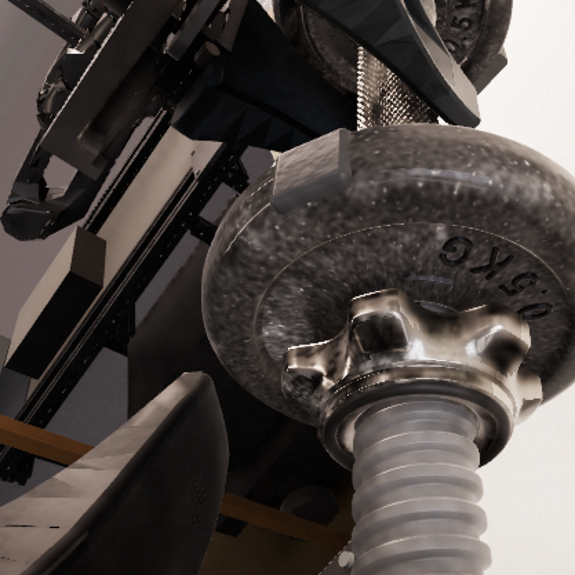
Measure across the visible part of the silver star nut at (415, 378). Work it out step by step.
Actual span ≈ 5.4 cm
Endpoints: (281, 381), (537, 376)
Span in pixels = sqrt((537 - 281)^2 + (381 - 376)^2) = 256 px
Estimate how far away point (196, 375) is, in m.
0.118
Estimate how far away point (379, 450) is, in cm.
11.4
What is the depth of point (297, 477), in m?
1.529
